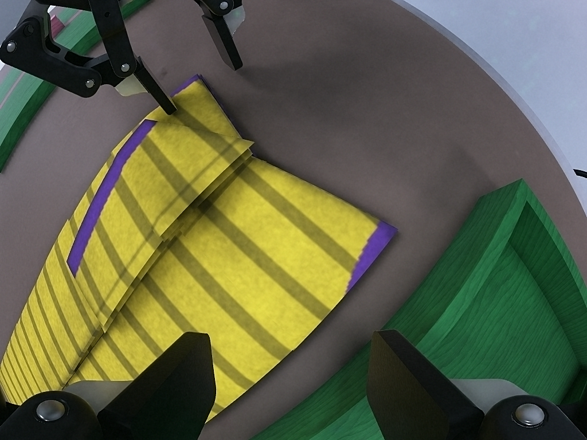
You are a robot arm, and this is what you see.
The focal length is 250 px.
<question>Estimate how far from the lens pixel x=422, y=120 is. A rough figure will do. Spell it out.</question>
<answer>Fourteen centimetres</answer>
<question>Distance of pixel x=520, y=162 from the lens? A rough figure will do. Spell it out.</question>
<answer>Thirteen centimetres</answer>
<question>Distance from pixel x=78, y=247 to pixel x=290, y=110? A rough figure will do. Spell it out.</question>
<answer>Fifteen centimetres</answer>
